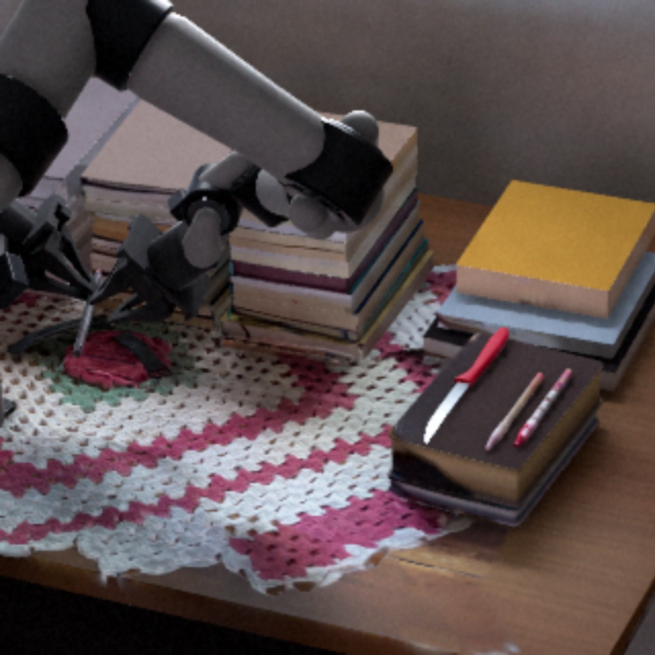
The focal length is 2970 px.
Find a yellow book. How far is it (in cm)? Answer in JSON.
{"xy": [572, 254], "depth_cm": 319.7}
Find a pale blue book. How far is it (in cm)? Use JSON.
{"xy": [584, 330], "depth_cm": 313.1}
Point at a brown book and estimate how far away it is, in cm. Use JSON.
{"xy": [463, 465], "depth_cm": 289.6}
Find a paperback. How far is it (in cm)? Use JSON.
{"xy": [387, 316], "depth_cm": 320.7}
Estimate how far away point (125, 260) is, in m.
2.934
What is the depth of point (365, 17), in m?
3.528
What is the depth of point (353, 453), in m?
3.012
